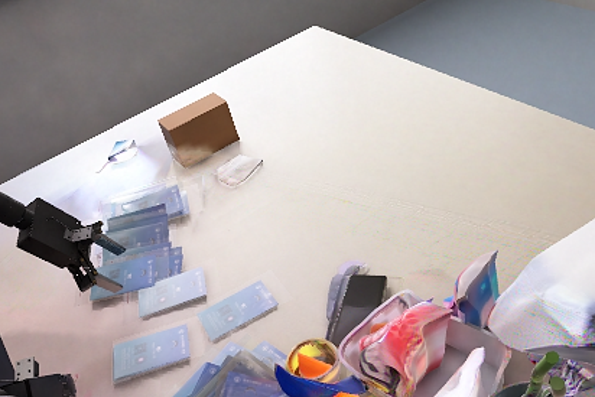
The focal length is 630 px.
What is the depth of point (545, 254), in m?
0.93
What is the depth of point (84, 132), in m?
3.01
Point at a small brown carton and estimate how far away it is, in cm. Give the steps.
Location: (188, 132)
Edge pixels: (167, 146), (230, 114)
Apparent size = √((230 − 167)² + (146 − 114)²) = 71 px
Physical size ≈ 17.5 cm
Depth = focal length × physical size ÷ apparent size = 630 × 17.5 ÷ 71 = 155.3 cm
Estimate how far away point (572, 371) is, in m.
0.79
